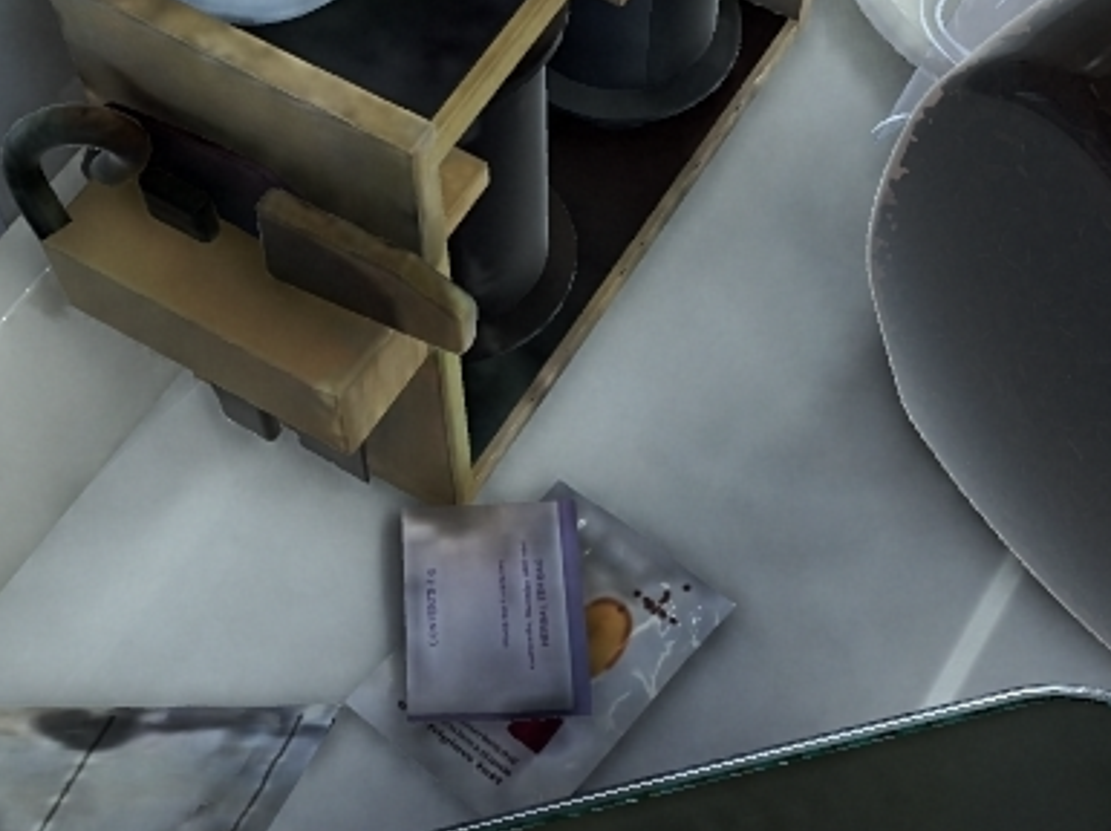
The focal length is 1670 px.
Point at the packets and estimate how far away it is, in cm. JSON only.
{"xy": [665, 630], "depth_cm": 55.5}
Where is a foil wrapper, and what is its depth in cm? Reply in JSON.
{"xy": [10, 815], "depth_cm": 53.3}
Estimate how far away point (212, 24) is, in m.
0.420
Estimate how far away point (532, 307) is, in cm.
57.3
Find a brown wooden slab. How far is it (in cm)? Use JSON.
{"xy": [440, 321], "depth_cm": 41.3}
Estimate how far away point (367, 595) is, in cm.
57.2
